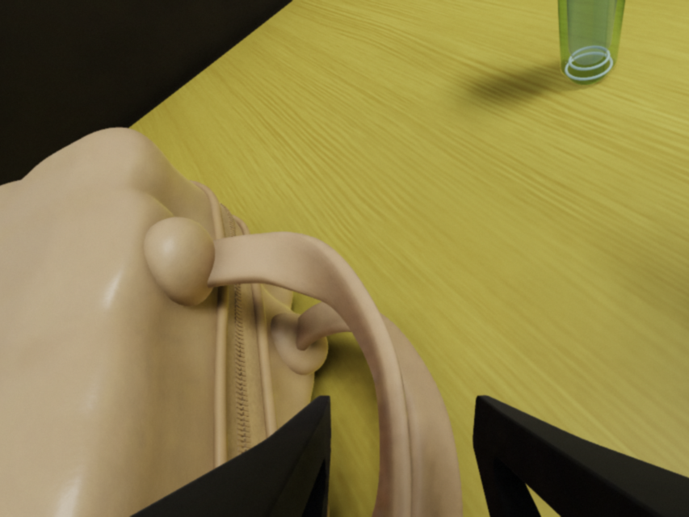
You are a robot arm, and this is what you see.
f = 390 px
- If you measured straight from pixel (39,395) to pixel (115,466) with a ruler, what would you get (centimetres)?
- 2.7 centimetres
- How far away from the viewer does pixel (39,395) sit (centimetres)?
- 10.1 centimetres
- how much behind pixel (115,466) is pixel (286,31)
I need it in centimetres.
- 41.9 centimetres
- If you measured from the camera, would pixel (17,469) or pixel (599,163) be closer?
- pixel (17,469)
